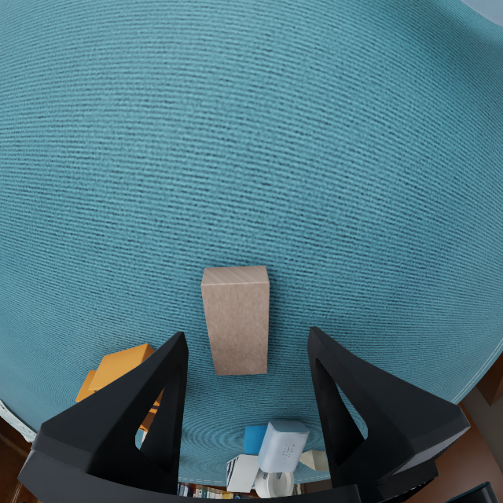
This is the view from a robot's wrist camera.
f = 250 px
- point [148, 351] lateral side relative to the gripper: Left
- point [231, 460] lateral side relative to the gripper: Left
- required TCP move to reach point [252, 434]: Right: 0.3cm, down: 13.0cm, forward: 0.7cm
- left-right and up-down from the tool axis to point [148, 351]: Left: 5.6cm, down: 1.9cm
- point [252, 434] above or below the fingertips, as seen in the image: Below
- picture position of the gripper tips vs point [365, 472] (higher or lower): Higher
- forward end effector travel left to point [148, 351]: 0.8cm
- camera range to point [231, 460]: 21.5cm
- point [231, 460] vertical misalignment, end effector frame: Down: 23.0cm
